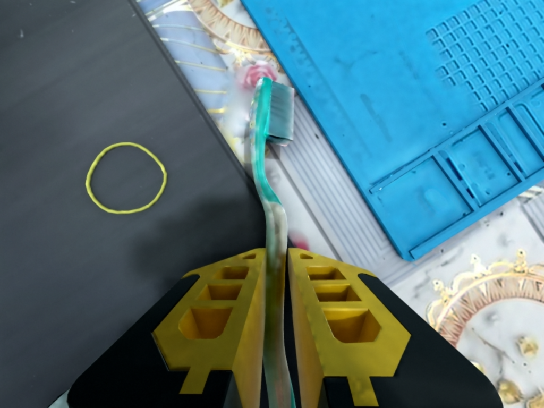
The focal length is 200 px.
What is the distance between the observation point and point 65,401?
3.59 inches

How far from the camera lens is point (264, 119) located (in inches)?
3.81

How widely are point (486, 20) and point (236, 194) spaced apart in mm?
195

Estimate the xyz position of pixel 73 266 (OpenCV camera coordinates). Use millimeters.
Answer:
(-118, 37, 117)

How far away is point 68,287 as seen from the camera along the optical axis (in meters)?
0.116

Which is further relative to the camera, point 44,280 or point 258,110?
point 44,280

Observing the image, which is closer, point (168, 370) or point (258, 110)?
point (168, 370)

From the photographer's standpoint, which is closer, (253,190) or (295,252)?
(295,252)

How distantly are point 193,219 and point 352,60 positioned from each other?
0.140m

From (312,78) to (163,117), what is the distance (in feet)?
0.315

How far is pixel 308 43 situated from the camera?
125mm

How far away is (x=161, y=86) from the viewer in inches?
4.84

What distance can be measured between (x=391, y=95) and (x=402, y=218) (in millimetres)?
76

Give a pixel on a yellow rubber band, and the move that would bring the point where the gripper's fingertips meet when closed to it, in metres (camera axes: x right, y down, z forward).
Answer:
[107,149], offset (-0.102, -0.058, 0.024)

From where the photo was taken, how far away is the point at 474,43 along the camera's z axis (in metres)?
0.125

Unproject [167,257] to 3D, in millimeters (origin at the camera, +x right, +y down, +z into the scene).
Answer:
(-62, 32, 117)

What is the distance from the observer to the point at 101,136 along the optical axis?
12.1 cm

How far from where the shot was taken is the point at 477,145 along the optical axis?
122 mm
